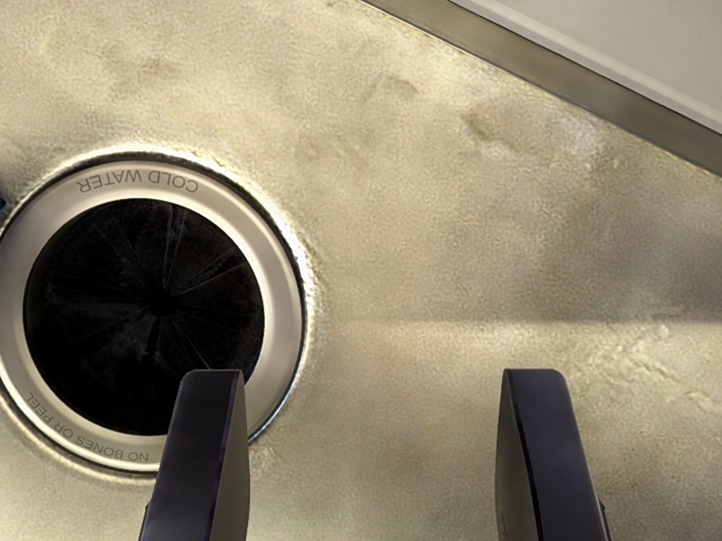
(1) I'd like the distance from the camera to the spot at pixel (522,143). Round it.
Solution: The z-distance from the camera to the spot at pixel (522,143) is 0.37 metres.
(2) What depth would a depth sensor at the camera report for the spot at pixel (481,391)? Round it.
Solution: From the lens, the spot at pixel (481,391) is about 0.39 metres away.
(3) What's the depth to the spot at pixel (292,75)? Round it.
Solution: The depth of the spot at pixel (292,75) is 0.37 metres.
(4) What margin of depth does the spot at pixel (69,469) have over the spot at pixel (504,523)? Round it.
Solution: The camera's distance to the spot at pixel (69,469) is greater than its distance to the spot at pixel (504,523) by 0.28 metres.
